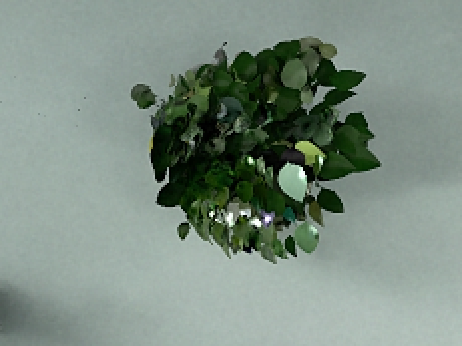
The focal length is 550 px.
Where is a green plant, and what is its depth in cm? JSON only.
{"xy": [247, 162], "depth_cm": 96.0}
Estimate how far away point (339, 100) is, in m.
1.006
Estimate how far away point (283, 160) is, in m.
0.963
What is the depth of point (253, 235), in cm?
97.0
